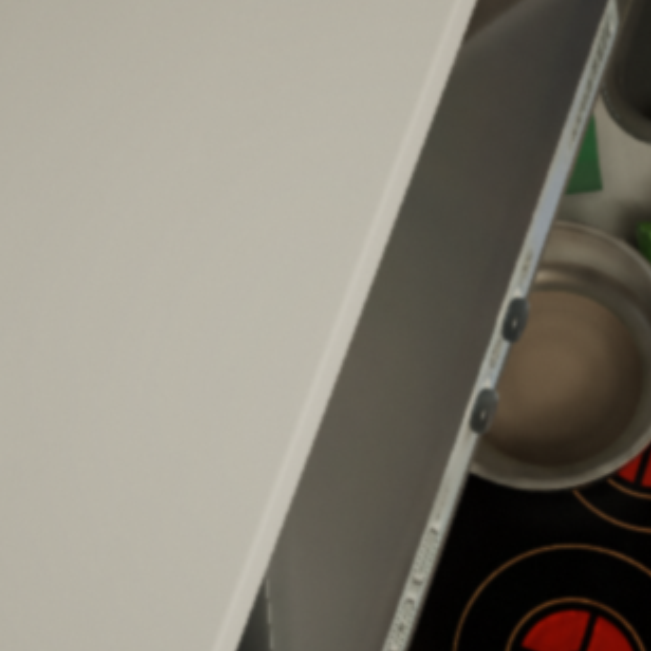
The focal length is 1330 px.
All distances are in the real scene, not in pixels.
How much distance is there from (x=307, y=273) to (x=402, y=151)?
2.9 cm

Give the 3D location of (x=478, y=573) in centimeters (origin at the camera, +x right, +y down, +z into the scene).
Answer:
(6.9, 11.3, 61.6)

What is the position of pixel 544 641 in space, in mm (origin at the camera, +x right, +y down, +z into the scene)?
(96, 139, 602)

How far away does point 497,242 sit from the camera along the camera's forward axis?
1.160ft

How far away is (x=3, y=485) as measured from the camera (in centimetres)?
24.8

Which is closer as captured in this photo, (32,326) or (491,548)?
(32,326)

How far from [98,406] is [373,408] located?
10.4cm

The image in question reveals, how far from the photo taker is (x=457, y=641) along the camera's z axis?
611 mm

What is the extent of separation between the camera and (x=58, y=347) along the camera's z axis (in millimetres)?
253

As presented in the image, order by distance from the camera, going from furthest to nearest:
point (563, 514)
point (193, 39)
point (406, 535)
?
point (563, 514) > point (406, 535) > point (193, 39)

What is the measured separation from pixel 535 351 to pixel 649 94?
0.168 meters

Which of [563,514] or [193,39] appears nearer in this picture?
[193,39]

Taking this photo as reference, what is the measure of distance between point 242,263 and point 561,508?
39.8 centimetres

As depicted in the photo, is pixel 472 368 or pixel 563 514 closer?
pixel 472 368

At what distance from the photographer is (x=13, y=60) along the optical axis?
0.274 meters

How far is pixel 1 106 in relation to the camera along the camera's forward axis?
27.2 centimetres

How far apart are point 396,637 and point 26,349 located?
140 millimetres

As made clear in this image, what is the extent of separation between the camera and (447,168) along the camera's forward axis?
347mm

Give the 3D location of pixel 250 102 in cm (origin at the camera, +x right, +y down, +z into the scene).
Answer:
(-1.5, -4.3, 25.7)

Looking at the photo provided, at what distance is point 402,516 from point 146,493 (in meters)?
0.113

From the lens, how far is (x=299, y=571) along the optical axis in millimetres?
327

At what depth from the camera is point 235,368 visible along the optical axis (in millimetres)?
243

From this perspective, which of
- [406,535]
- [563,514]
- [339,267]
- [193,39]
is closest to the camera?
[339,267]
